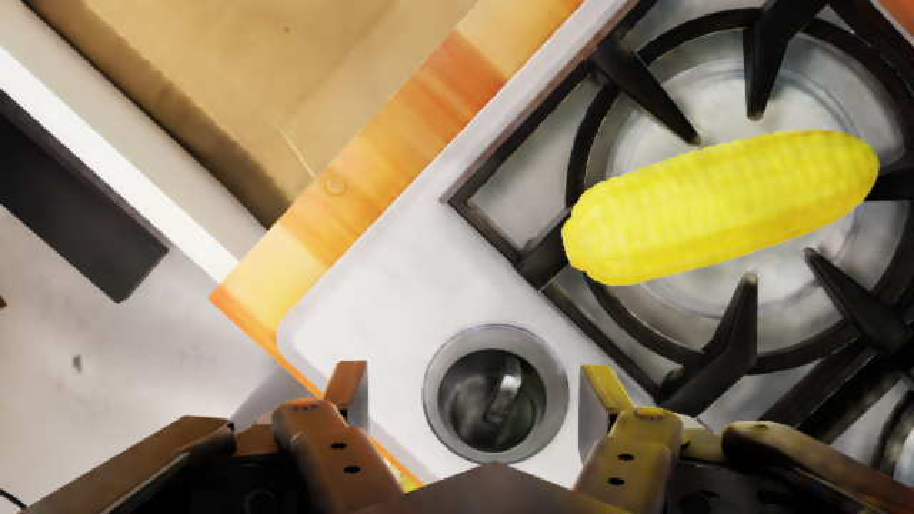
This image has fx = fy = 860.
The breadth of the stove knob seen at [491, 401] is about 3.7 cm.
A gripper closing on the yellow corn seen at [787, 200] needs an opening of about 3.3 cm.
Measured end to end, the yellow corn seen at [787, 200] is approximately 9.0 cm.
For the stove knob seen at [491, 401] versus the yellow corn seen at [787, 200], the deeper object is the stove knob.
